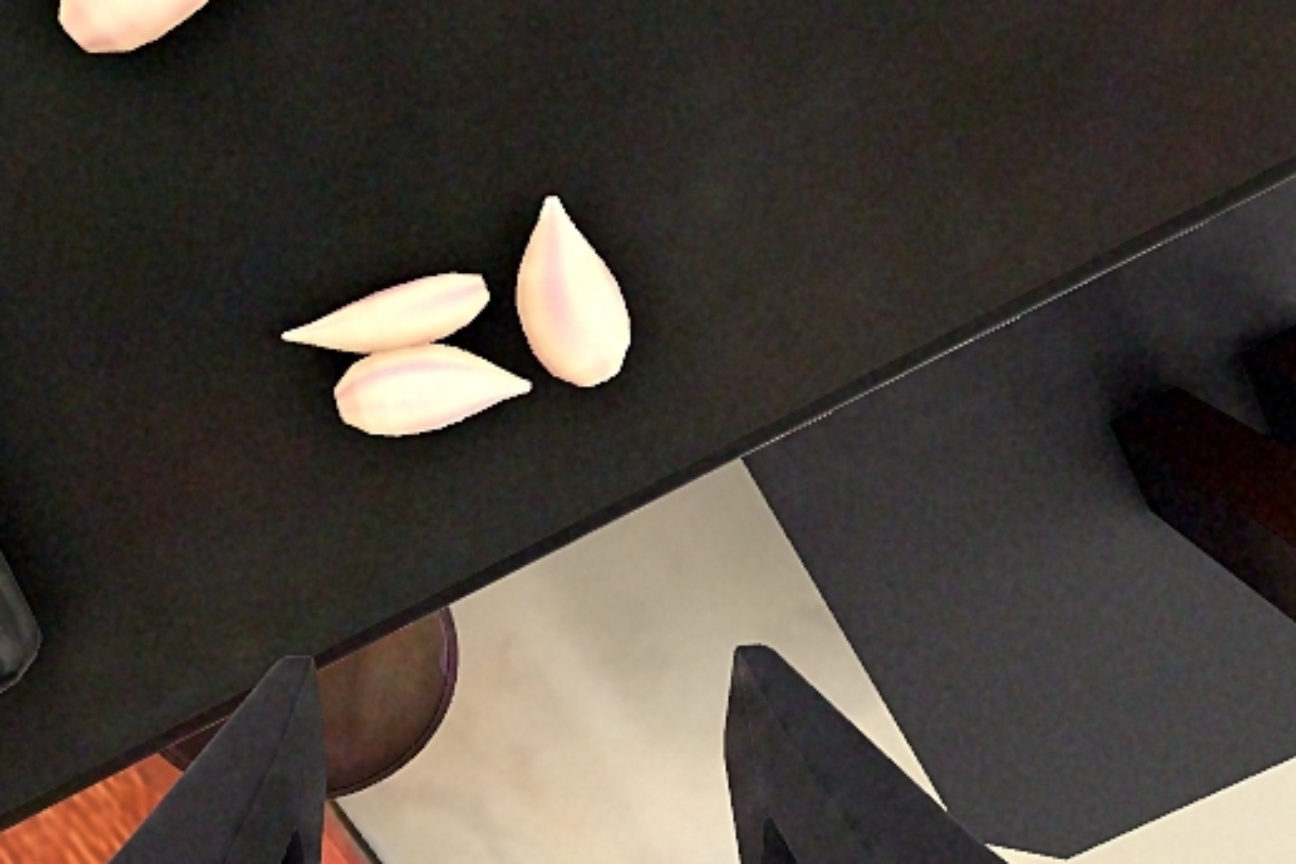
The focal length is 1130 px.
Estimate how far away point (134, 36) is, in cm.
18.3
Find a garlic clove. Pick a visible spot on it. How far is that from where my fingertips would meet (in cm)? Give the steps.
Where the fingertips would meet: at (524, 699), depth ≈ 10.6 cm
Garlic clove: at (556, 320), depth ≈ 19.5 cm
Ahead = object depth - fingertip depth = 19.5 - 10.6 = 8.9 cm
Right of the fingertips ≈ 0.9 cm
Down from the fingertips ≈ -4.1 cm
Total distance = √(ahead² + right² + down²) = √(8.9² + 0.9² + (-4.1)²) = 9.8 cm
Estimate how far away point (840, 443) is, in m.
0.79
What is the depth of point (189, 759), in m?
0.83
